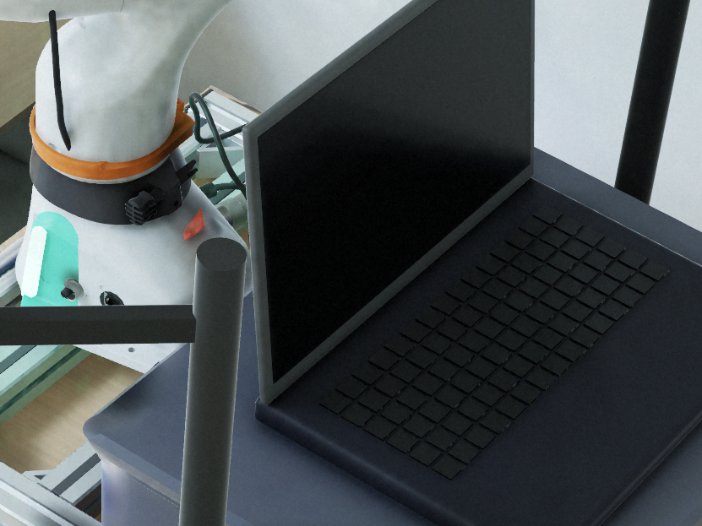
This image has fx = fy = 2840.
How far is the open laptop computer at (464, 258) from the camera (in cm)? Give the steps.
Actual size ≈ 37.5 cm
Endpoints: (321, 68), (636, 487)
Size in pixels = √((636 - 321)² + (487 - 68)²) = 524 px
Distance from the camera = focal length × actual size / size in pixels = 2840 × 37.5 / 524 = 203.2 cm
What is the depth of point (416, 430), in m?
2.042
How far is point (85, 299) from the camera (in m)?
2.304
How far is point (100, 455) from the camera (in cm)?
206.4
